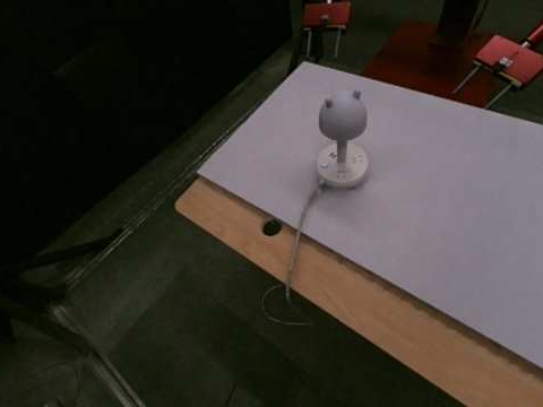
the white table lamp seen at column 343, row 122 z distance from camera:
427 millimetres
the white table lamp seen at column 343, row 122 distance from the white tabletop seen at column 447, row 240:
294 millimetres
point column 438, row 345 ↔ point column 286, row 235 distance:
333 millimetres
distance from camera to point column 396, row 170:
560 millimetres
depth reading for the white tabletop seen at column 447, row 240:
459 millimetres
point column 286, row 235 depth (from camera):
567 millimetres
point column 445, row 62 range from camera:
1163 millimetres
